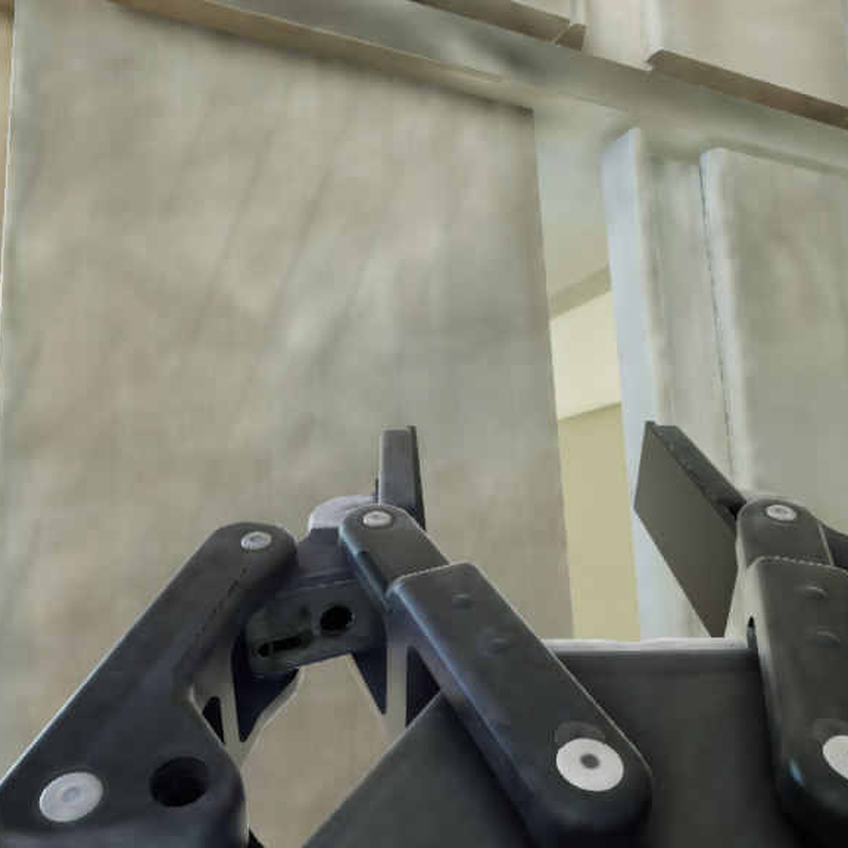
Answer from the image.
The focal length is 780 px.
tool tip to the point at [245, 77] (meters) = 0.139
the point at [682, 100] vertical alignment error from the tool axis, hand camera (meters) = up 0.072
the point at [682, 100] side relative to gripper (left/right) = right
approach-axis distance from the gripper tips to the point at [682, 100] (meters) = 0.149
